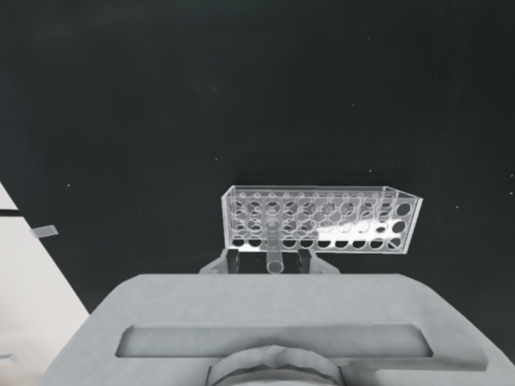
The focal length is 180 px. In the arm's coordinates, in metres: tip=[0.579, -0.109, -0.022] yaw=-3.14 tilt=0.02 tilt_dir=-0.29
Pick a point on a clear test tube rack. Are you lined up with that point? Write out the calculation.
Clear test tube rack: at (324, 210)
Spot straight below the gripper: (268, 249)
Error right in the picture ≈ 0.085 m
Error up in the picture ≈ 0.011 m
Picture right, in the arm's axes = (cos(yaw), sin(yaw)) = (cos(-3.14), sin(-3.14)) = (-1.000, -0.002)
Picture up, in the arm's axes = (-sin(yaw), cos(yaw)) = (0.002, -1.000)
Move = error right × picture right + error up × picture up = 0.085 × (-1.000, -0.002) + 0.011 × (0.002, -1.000) = (-0.085, -0.011) m
New position = tip + move = (0.579, -0.109) + (-0.085, -0.011) = (0.494, -0.120) m
Distance to move = √((-0.085)² + (-0.011)²) = 0.086 m
Lined up (within 0.02 m)? 0.086 ≥ 0.02, so no
